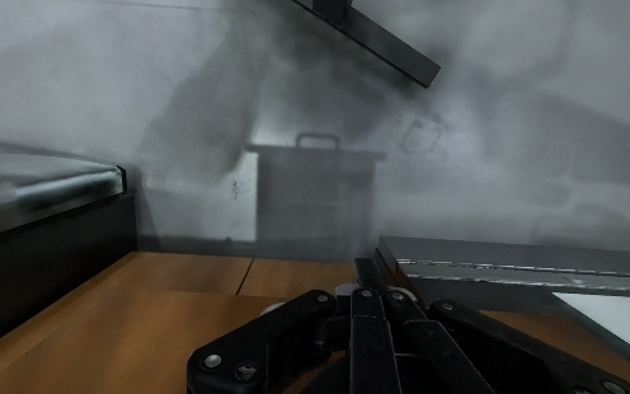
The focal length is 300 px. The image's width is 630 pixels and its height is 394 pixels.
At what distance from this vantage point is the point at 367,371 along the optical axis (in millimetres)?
75

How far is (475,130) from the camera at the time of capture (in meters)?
0.88

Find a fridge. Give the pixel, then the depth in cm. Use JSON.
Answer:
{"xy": [24, 191], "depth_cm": 53.7}

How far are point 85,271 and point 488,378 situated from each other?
2.777ft

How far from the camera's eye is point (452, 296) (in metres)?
0.56

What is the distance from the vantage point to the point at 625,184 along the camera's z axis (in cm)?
91.5

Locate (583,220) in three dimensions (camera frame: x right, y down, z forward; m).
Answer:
(0.816, 0.078, 0.935)

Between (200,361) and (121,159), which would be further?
(121,159)

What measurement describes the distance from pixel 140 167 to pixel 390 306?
954 mm

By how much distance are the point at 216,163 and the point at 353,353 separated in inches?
34.33

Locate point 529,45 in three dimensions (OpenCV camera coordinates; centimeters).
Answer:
(56.5, -39.5, 83.7)

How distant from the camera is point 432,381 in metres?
0.08

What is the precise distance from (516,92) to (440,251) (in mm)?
488

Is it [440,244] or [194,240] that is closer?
[440,244]

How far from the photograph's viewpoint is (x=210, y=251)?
943mm

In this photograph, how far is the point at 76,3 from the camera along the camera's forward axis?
0.81m

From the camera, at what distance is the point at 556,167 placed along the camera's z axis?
0.90 m

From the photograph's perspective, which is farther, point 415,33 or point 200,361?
point 415,33
